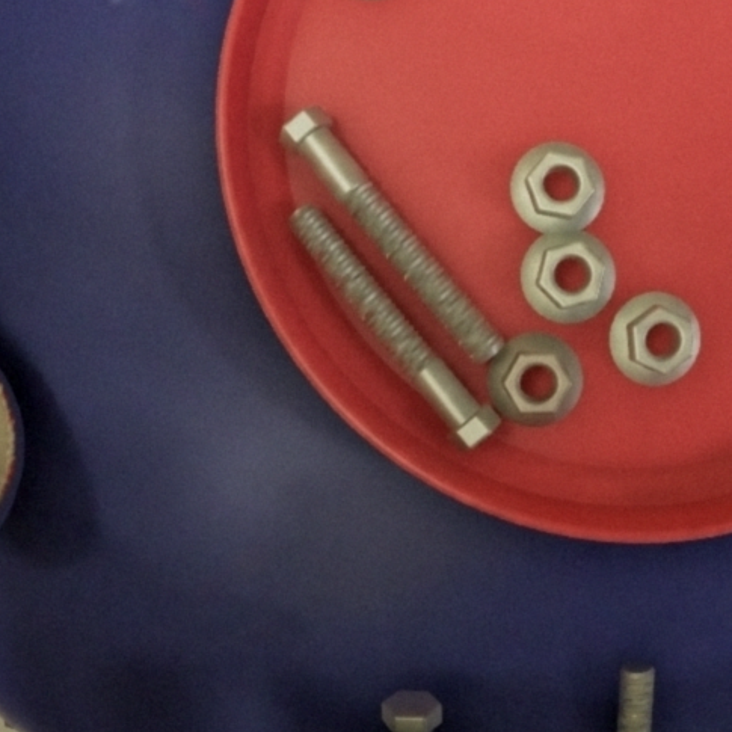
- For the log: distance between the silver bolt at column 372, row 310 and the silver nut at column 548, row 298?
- 2.5 cm
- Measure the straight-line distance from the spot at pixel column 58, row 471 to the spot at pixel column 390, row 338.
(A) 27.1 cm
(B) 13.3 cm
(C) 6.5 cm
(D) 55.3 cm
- C
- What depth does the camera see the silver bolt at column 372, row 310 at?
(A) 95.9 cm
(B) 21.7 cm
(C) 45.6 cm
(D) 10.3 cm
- D
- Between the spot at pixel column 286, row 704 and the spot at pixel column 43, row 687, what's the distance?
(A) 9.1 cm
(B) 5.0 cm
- B
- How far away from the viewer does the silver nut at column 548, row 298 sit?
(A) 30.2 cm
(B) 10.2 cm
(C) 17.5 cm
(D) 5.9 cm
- B
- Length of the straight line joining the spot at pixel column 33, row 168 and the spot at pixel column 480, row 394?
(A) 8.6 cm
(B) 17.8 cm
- A
